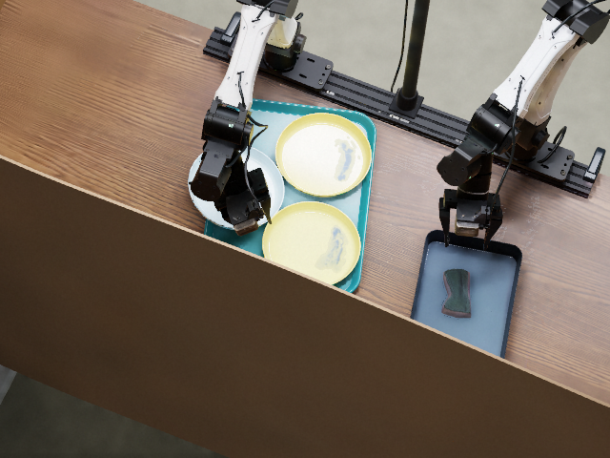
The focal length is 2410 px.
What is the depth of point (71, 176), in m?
4.56
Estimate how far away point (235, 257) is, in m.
3.70
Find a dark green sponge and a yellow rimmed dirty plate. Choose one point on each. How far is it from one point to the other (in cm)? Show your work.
Dark green sponge: at (461, 288), depth ≈ 446.0 cm
Yellow rimmed dirty plate: at (317, 162), depth ≈ 459.9 cm
Offset in the image plane ≈ 35.6 cm
Depth offset = 459.9 − 446.0 = 13.9 cm
Straight-line distance = √(offset in the image plane² + depth offset²) = √(35.6² + 13.9²) = 38.2 cm
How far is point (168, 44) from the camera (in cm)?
472.0
